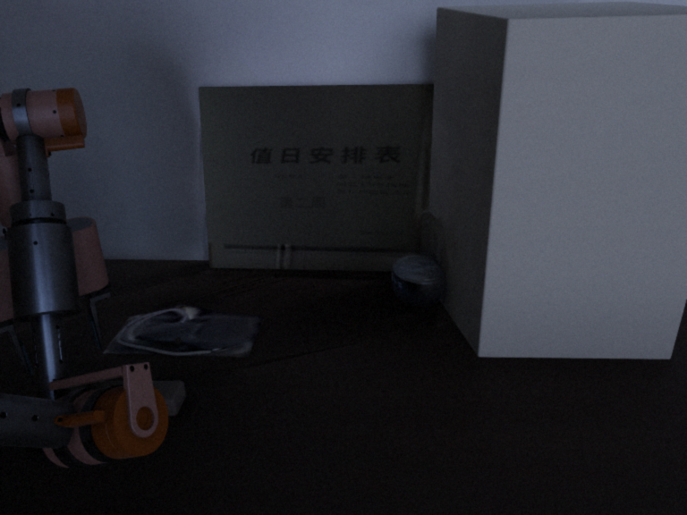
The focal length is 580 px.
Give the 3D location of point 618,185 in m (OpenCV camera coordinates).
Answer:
(0.312, -0.082, 0.663)

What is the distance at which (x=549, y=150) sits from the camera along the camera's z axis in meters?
0.65

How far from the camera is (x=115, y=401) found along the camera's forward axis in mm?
494

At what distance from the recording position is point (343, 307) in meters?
0.91

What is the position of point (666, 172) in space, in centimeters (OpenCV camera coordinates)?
(36.2, -9.6, 65.2)

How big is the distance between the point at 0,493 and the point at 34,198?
0.30 metres

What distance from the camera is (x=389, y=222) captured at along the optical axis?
3.216ft

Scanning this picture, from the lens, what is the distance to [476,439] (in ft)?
2.12

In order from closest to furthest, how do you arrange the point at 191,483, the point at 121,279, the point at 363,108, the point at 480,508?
the point at 480,508 < the point at 191,483 < the point at 363,108 < the point at 121,279

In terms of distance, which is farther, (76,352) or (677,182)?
(76,352)

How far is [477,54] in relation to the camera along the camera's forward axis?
0.67m

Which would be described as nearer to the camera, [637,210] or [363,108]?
[637,210]

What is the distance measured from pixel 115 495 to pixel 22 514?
87mm

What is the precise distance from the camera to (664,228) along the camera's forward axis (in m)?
0.68

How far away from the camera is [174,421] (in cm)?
68.6

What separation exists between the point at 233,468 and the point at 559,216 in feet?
1.52

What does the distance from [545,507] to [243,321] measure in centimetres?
48.6

